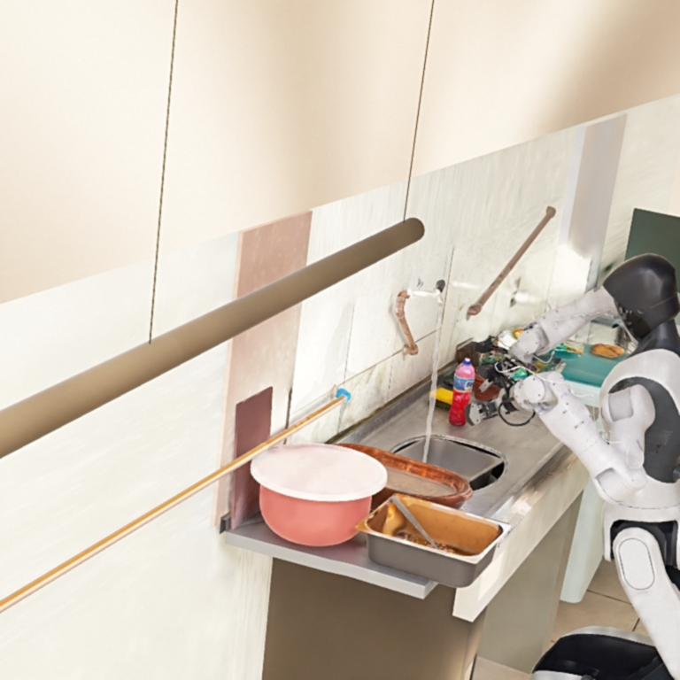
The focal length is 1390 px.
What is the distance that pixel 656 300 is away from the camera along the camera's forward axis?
3952mm

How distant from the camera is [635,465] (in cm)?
361.9

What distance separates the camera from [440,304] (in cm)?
423.0

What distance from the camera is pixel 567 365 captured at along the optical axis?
17.359ft

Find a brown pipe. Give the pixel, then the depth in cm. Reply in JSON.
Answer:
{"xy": [140, 521], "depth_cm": 311.4}

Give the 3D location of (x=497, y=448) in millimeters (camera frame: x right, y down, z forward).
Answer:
(495, 342, 4376)

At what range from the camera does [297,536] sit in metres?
3.471

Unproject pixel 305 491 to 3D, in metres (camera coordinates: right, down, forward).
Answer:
(-0.085, 0.371, 3.395)

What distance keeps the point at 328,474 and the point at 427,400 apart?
1224mm

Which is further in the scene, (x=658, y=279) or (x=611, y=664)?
(x=611, y=664)

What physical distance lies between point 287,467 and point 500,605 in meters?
1.597

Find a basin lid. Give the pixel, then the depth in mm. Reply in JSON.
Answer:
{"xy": [303, 461], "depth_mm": 3591}

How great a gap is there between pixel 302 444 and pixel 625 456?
849mm

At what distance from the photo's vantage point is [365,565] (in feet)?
11.321

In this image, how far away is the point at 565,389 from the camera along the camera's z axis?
3.621 metres

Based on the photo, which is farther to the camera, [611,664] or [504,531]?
[611,664]

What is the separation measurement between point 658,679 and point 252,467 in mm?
1525

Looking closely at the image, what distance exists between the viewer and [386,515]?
358.9 centimetres

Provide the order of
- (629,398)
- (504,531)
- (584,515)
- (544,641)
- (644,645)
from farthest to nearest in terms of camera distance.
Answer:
(584,515), (544,641), (644,645), (629,398), (504,531)
